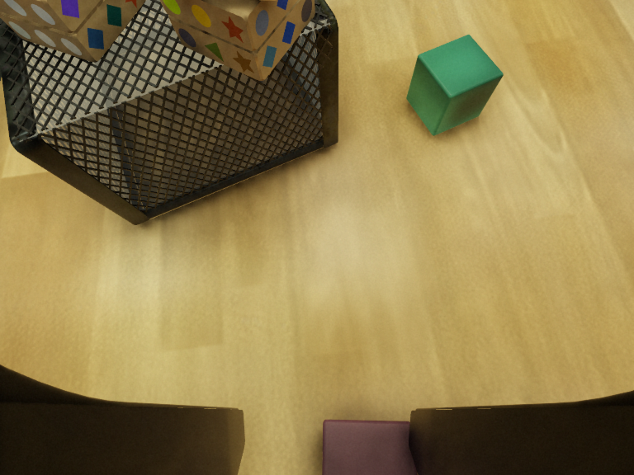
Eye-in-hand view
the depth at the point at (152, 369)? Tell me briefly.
Depth: 0.126 meters.
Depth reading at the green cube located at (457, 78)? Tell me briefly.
0.132 meters from the camera.
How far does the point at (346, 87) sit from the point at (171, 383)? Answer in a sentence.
I'd say 0.156 meters.
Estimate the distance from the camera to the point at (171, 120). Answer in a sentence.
Its depth is about 0.105 meters.
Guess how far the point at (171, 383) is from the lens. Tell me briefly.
Depth: 0.124 meters.
